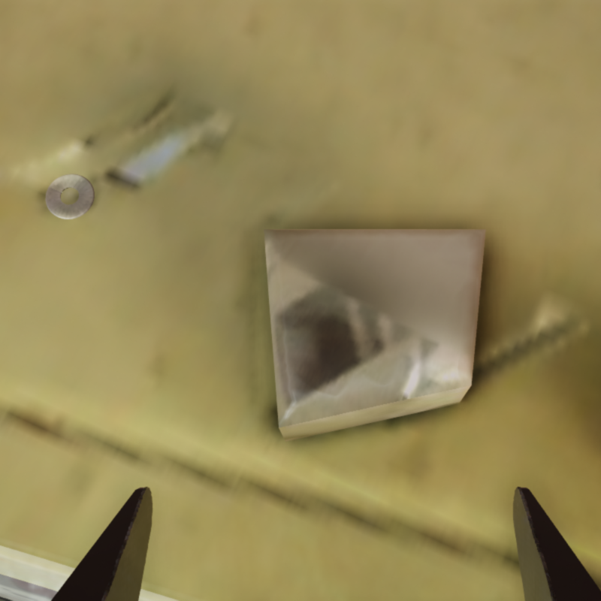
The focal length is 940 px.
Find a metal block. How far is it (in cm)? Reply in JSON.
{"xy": [389, 303], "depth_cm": 17.1}
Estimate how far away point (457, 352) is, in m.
0.169
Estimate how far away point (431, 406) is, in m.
0.185
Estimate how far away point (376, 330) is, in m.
0.170
